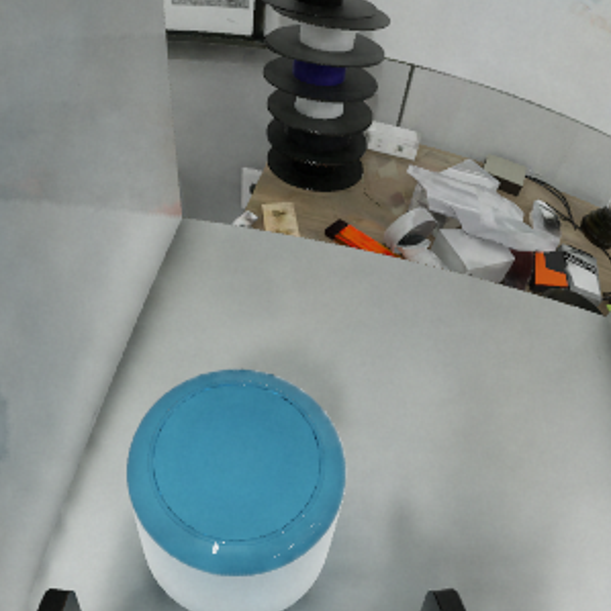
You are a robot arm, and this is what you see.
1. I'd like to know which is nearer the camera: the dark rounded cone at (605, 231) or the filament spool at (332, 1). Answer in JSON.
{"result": "filament spool"}
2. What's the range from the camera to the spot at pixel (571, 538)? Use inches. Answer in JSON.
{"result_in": 7}
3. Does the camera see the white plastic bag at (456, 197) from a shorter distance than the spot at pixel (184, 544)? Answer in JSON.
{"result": false}
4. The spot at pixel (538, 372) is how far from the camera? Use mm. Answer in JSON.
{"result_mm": 249}
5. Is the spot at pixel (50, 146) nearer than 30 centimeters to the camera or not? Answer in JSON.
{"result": true}
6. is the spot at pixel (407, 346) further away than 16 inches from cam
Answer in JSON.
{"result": false}
